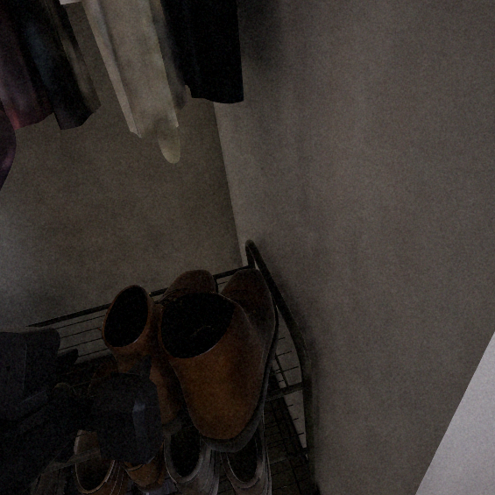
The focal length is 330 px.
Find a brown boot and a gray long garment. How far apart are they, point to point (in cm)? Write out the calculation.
Brown boot: at (212, 353), depth ~ 31.8 cm
Gray long garment: at (132, 8), depth ~ 25.0 cm
Gap in the image plane ~ 29.3 cm
Depth gap = 31.8 - 25.0 = 6.8 cm
Distance = sqrt(gap in the image plane**2 + depth gap**2) = sqrt(29.3**2 + 6.8**2) = 30.1 cm
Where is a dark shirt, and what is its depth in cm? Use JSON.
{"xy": [63, 61], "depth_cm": 31.1}
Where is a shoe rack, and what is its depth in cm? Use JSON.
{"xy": [265, 272], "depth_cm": 53.5}
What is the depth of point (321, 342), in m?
0.397
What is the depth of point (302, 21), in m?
0.232
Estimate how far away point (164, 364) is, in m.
0.389
